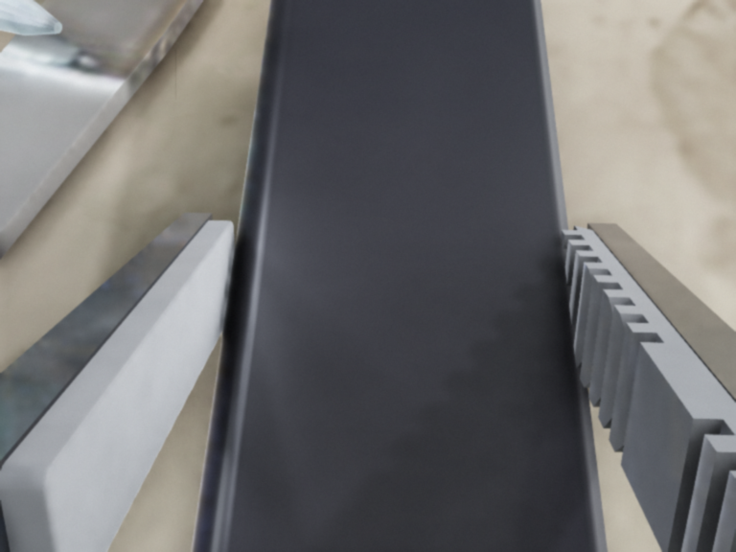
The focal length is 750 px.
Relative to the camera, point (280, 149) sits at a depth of 10.0 cm.
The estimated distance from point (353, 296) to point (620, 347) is 3.2 cm.
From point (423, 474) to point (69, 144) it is 9.0 cm.
